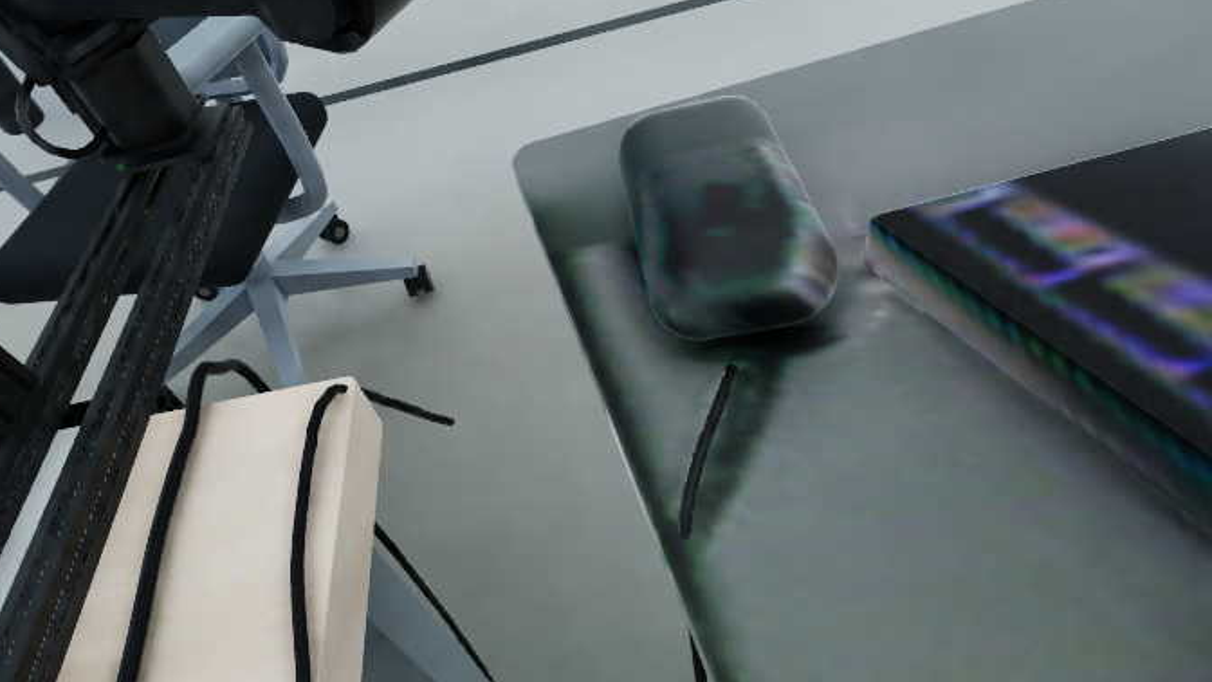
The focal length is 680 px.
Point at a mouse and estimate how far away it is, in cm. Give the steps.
Position in the image: (700, 228)
Edge pixels: (634, 238), (809, 198)
Size in pixels = sqrt((809 - 634)^2 + (238 - 198)^2) = 180 px
Physical size: about 5.9 cm
Depth = focal length * physical size / size in pixels = 680 * 5.9 / 180 = 22.3 cm
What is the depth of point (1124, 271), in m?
0.20
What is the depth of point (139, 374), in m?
0.35
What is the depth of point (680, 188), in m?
0.24
